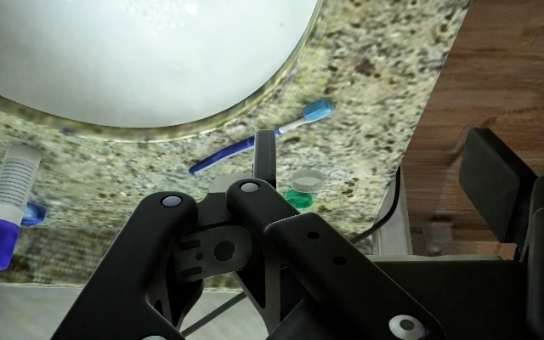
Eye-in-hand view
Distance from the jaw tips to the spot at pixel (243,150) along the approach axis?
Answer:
~25.3 cm
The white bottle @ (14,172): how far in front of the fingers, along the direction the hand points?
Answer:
~24.8 cm
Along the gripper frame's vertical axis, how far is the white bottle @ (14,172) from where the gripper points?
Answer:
14.4 cm down
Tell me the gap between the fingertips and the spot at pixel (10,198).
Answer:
~39.2 cm
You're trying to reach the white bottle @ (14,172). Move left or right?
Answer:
left
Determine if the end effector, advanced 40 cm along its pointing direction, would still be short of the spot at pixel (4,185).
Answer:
no
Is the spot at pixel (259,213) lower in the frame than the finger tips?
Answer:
yes
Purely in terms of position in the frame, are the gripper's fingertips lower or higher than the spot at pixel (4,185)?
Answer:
higher
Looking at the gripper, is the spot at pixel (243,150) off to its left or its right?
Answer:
left
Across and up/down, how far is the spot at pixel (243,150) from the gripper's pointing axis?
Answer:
6.0 cm left, then 12.3 cm down
